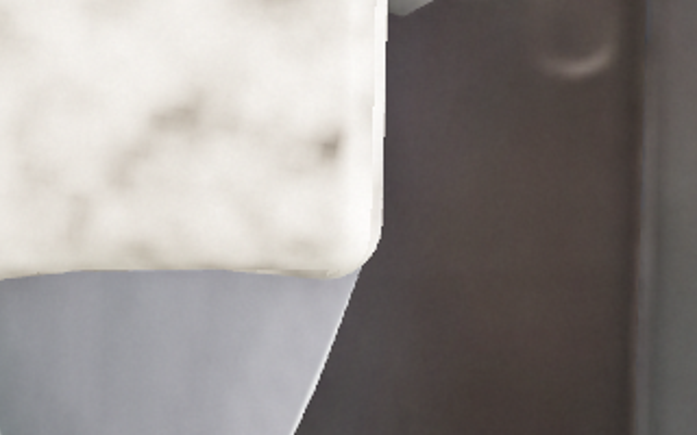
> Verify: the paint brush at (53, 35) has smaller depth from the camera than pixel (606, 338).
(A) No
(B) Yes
B
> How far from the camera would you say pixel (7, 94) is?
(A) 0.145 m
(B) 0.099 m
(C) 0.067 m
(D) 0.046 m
C
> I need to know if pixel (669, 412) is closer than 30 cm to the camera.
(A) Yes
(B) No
A
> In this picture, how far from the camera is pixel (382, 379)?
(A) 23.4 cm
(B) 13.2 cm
B
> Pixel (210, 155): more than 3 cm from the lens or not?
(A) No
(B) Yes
B
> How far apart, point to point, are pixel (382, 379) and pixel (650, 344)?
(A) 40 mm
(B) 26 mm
B
